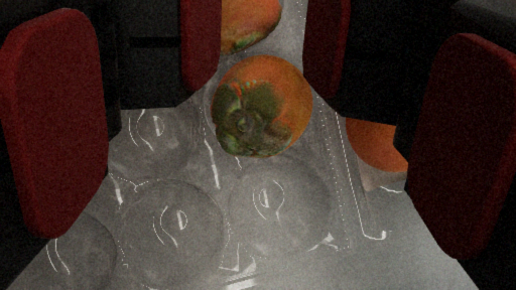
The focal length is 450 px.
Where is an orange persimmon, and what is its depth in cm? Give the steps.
Position in the image: (260, 124)
Edge pixels: (211, 118), (312, 93)
Apparent size = sqrt((312 - 211)^2 + (118 - 93)^2) = 104 px
True size: about 4.1 cm
Distance = focal length * true size / apparent size = 450 * 4.1 / 104 = 17.7 cm
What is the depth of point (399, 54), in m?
0.117
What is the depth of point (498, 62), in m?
0.062
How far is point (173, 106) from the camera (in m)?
0.128
